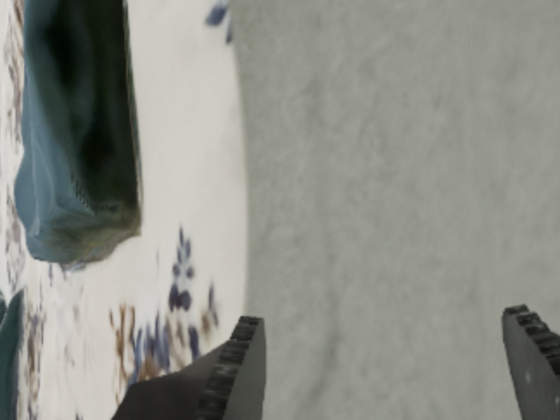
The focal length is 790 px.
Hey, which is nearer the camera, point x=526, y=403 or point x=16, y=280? Point x=526, y=403
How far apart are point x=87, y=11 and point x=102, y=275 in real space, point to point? 19.0 centimetres
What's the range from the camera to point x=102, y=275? 59.7 centimetres
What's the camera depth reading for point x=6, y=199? 145.0 centimetres
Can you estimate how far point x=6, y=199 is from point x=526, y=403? 144.1 centimetres
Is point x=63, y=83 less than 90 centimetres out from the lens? Yes
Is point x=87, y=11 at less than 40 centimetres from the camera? No
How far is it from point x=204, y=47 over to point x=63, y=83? 15.4 centimetres
